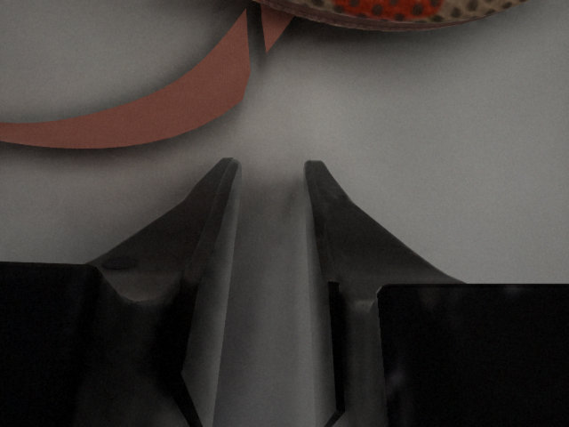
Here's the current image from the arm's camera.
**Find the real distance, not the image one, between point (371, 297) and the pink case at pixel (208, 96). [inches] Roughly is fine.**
4 inches

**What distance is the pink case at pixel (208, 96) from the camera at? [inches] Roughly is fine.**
6 inches

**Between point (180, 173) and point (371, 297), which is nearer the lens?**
point (371, 297)

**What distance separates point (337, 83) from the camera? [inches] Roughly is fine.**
6 inches

